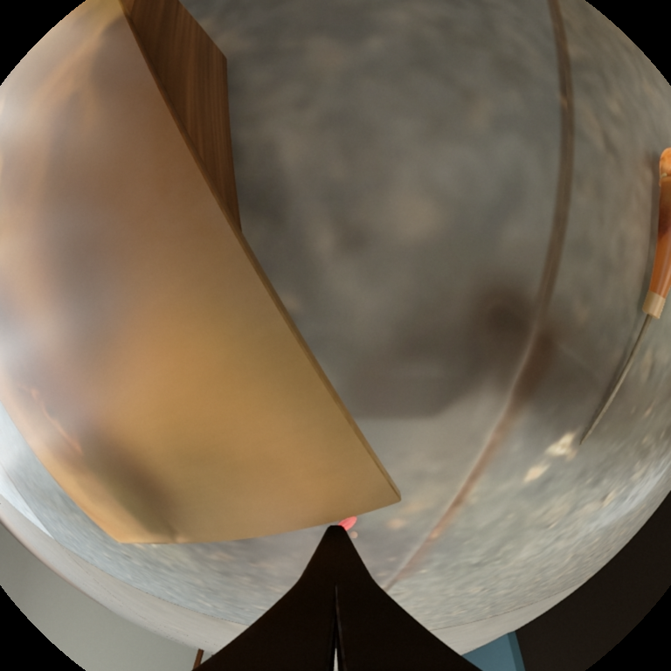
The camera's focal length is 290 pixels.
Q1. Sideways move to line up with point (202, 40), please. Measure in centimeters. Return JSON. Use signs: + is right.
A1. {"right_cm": -5.6}

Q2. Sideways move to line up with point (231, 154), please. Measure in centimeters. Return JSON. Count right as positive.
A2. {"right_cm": -4.9}

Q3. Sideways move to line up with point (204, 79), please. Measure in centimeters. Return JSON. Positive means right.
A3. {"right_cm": -5.3}

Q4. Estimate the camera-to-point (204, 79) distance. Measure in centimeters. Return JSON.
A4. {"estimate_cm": 7.6}

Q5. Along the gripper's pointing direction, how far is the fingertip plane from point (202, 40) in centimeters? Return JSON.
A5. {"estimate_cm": 1.1}

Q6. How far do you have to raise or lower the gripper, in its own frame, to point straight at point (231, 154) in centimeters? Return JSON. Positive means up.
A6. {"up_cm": 14.4}

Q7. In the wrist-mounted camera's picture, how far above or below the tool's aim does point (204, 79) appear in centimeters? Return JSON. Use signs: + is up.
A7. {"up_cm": 16.8}

